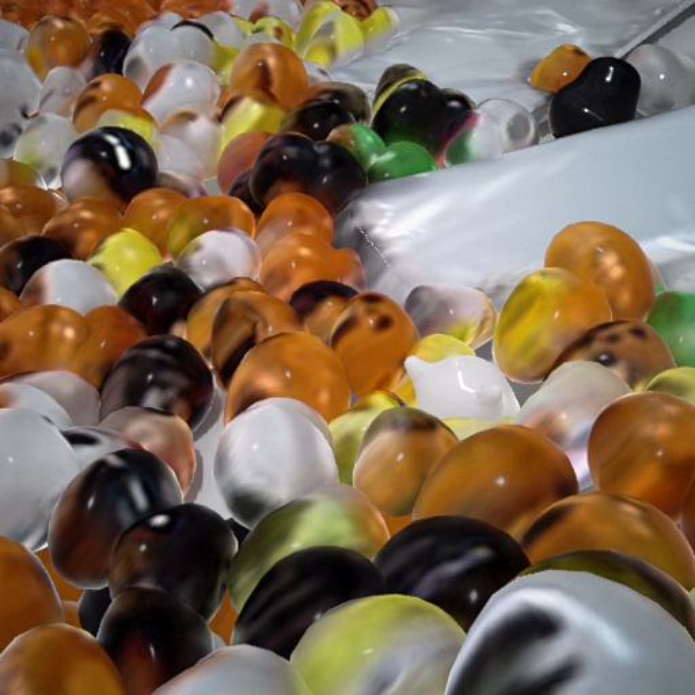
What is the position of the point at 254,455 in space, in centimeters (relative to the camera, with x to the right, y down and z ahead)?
(-2.2, 2.6, 22.4)

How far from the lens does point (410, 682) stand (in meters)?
0.15

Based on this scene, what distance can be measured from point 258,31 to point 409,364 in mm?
379

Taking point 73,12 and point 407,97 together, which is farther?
point 73,12

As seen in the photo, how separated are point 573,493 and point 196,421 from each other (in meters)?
0.15

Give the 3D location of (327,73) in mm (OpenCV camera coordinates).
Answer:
(-10, -142, 488)

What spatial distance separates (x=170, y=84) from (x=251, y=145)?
0.213 feet

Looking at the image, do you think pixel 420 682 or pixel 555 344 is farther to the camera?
pixel 555 344

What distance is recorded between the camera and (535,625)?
0.13m

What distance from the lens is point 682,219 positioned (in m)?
0.34

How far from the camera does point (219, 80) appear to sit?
0.50 metres

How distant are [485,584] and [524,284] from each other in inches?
5.00

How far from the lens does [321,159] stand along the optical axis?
39.8 centimetres

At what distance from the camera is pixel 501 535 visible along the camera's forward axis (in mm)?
187

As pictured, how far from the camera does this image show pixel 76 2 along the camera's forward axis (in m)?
0.71

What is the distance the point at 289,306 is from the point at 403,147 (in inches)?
4.99

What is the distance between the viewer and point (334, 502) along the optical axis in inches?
8.57

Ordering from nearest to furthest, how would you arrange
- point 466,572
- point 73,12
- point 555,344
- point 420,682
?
point 420,682 < point 466,572 < point 555,344 < point 73,12

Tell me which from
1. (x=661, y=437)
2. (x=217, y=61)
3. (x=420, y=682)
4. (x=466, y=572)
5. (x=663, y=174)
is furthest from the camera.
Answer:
(x=217, y=61)

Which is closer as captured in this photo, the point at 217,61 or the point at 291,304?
the point at 291,304

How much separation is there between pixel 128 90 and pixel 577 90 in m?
0.22

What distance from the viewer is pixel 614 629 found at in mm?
127

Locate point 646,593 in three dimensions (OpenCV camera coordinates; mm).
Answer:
(48, 39, 150)
